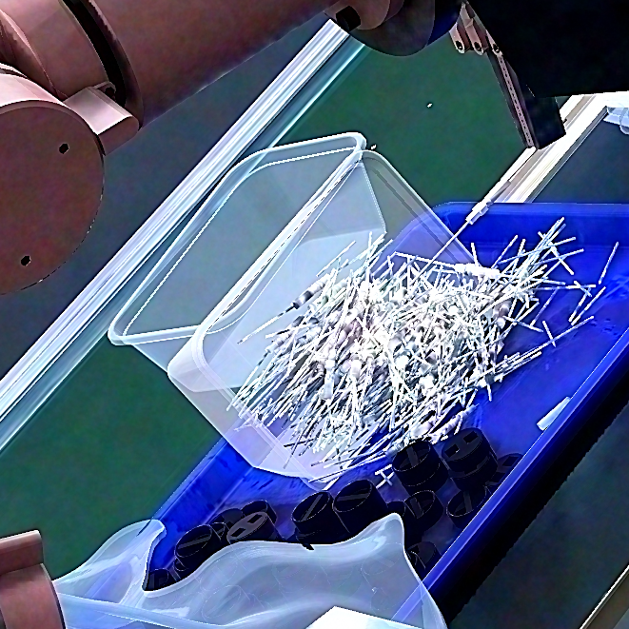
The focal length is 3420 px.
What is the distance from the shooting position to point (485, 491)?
182.9 cm

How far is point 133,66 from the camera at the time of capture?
1387 millimetres

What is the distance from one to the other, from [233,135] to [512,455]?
64.1 centimetres

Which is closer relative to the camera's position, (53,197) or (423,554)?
(53,197)

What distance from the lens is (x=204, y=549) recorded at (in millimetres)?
1889

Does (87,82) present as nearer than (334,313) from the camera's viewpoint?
Yes

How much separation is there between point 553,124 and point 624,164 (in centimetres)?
16.1

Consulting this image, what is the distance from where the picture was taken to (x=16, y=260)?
1.361 metres

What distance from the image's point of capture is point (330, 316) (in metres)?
1.988

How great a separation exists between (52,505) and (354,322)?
0.926ft

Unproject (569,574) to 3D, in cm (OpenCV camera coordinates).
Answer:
(13.0, 13.3, 174.3)

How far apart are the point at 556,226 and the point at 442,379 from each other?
0.141m

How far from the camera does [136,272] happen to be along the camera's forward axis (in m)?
2.340

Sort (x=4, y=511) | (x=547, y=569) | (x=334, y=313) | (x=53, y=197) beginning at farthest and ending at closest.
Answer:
(x=4, y=511) → (x=334, y=313) → (x=547, y=569) → (x=53, y=197)

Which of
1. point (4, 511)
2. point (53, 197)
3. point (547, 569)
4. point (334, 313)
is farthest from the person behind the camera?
point (4, 511)

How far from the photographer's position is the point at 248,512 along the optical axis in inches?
77.03

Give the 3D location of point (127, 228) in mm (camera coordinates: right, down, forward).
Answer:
(-132, -61, 2428)

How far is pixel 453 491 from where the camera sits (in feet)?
6.117

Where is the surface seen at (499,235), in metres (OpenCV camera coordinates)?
(0.111, -0.047, 2.050)

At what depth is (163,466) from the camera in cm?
211.5

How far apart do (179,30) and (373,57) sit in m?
1.048

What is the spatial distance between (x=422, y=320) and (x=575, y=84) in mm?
392
